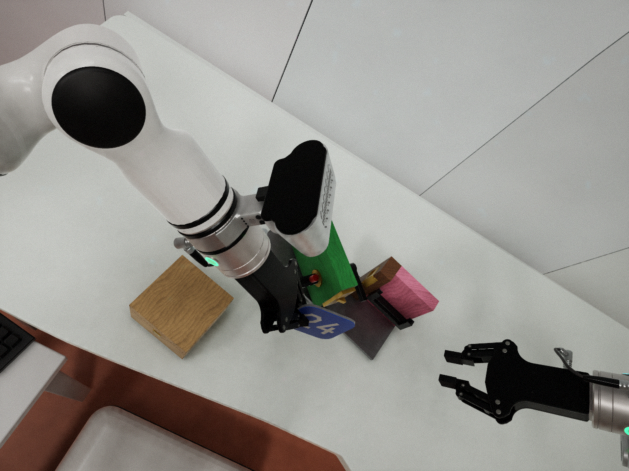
Prompt: For this photo, is pixel (503,175) or the plate @ (320,320) closer to the camera? Use a full sentence.
Response: When pixel (503,175) and the plate @ (320,320) are compared by distance to the camera, the closer is the plate @ (320,320).

Prompt: For this image, determine the depth of pixel (477,461). I need it in cm. Use a full sentence.
Response: From where the picture was taken, pixel (477,461) is about 70.2 cm away.

Prompt: Compute the norm of the vector from the plate @ (320,320) to the box @ (185,308). I need it in cm. Use a full sentence.
Response: Between the plate @ (320,320) and the box @ (185,308), the distance is 20.4 cm.

Prompt: How far does the box @ (185,308) lie from the point of view of this shot, in cm? Use a full sentence.
Response: From the viewpoint of this photo, the box @ (185,308) is 55.7 cm away.

Prompt: i need the depth for pixel (475,200)
I need it in cm. Use a full sentence.
Response: The estimated depth of pixel (475,200) from the camera is 85.9 cm.

Prompt: Tell me how far into the scene pixel (491,168) sits, measured from the camera. I need it in cm. Tell me briefly.
Response: The camera sees pixel (491,168) at a depth of 77.5 cm.

Prompt: Tell me if pixel (549,36) is farther away than pixel (550,241). Yes or no?
Response: no

